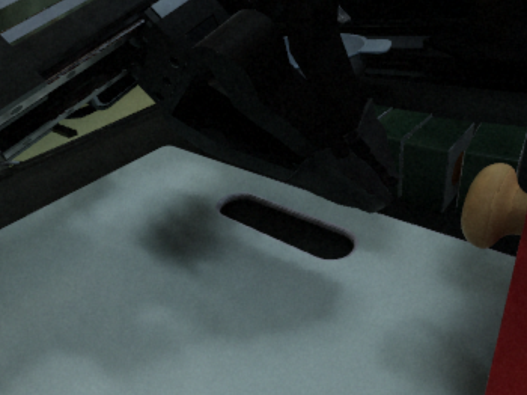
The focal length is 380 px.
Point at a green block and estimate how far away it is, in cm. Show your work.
Position in the image: (432, 181)
Edge pixels: (420, 207), (443, 117)
Span in the image = sqrt((443 - 420)**2 + (207 - 117)**2) = 93 px
Actual span ~ 5.0 cm
Distance from the camera = focal length * actual span / span in the image = 380 * 5.0 / 93 = 20.4 cm
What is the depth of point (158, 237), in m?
0.200
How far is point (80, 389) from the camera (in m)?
0.131
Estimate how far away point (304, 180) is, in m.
0.128
